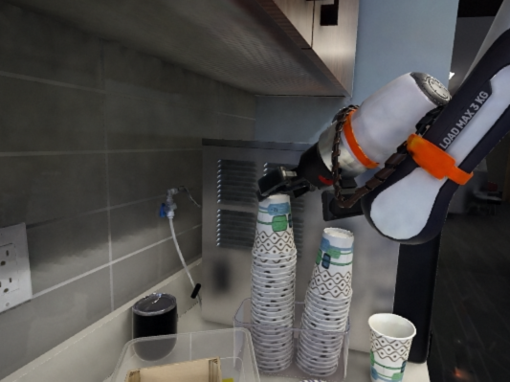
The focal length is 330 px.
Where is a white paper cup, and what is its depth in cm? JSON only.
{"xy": [390, 340], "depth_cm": 59.0}
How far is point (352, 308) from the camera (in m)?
0.713
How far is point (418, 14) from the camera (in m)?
1.028
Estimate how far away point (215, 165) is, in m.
0.748
